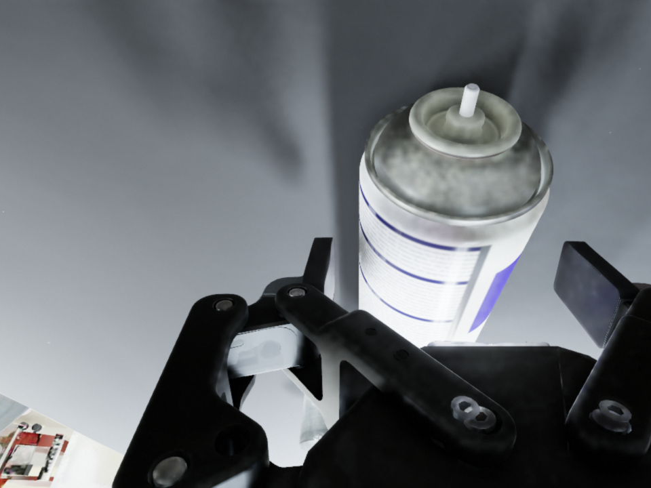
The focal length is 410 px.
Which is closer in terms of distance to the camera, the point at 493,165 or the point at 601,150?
the point at 493,165

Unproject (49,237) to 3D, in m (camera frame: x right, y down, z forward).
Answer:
(-0.143, -0.003, 0.225)

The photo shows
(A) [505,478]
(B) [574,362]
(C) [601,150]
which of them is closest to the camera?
(A) [505,478]

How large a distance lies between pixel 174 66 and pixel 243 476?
0.421 feet

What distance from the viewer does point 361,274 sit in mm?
164

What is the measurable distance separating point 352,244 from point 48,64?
14.0 centimetres

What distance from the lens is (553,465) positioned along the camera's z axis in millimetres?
66

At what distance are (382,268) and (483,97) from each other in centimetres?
6.2

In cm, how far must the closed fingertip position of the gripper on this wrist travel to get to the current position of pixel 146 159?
12.6

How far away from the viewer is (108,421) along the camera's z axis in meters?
0.52

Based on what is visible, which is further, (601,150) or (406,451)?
(601,150)

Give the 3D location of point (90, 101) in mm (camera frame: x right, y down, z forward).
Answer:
(-85, -52, 156)

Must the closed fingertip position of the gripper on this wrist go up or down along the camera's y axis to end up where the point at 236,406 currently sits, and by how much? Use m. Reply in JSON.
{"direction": "down", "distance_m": 0.041}

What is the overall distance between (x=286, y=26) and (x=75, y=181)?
0.12m

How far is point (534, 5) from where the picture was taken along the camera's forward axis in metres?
0.12

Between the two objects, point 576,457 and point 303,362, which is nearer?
point 576,457

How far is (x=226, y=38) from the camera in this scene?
0.436ft

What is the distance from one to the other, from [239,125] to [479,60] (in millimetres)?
89

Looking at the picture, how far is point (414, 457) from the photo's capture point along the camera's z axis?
0.226ft

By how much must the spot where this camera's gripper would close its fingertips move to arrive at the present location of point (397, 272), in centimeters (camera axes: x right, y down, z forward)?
(-2.3, 0.9, -3.4)

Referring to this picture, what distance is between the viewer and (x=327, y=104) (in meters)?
0.15

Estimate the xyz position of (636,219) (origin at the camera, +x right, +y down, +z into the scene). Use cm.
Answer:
(14.6, -1.2, 18.2)

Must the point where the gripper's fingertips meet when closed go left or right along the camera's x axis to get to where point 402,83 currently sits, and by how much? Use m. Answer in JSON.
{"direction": "left", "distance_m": 0.020}

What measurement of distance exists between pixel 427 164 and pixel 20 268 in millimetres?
251

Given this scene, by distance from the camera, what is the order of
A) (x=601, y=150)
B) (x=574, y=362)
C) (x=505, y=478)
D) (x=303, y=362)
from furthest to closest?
(x=601, y=150), (x=303, y=362), (x=574, y=362), (x=505, y=478)

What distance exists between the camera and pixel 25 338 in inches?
13.05

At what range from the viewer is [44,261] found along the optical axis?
244 mm
